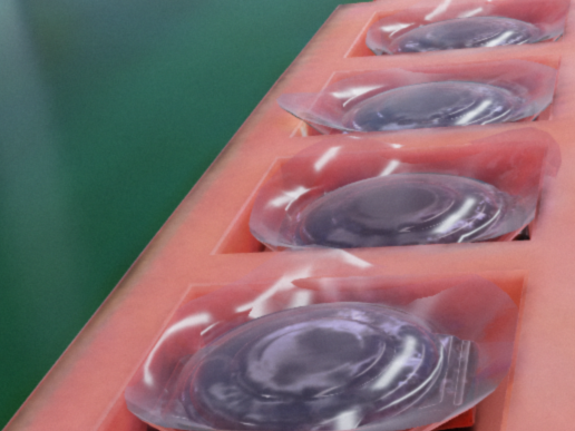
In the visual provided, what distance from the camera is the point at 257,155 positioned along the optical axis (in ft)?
1.084

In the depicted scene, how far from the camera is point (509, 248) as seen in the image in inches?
10.10

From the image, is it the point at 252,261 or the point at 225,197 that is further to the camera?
the point at 225,197

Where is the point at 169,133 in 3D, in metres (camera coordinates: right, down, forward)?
(-0.040, -0.028, 0.455)

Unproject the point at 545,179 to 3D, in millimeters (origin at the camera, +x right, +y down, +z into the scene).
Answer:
(55, -8, 287)

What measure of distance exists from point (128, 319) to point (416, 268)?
0.055 meters

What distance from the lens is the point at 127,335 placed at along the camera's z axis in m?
0.247

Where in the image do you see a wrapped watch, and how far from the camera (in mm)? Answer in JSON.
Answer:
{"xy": [359, 376], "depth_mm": 221}

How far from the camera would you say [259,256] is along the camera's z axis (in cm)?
27.1

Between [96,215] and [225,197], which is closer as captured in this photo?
[225,197]

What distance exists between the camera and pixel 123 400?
0.227 meters

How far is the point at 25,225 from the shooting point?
389mm

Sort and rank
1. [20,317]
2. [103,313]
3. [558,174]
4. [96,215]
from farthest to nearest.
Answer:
[96,215]
[20,317]
[558,174]
[103,313]

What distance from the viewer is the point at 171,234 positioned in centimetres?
29.0

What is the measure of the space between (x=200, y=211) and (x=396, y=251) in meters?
0.056

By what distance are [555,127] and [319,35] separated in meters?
0.135

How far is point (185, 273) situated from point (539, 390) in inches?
3.45

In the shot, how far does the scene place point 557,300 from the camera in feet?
0.766
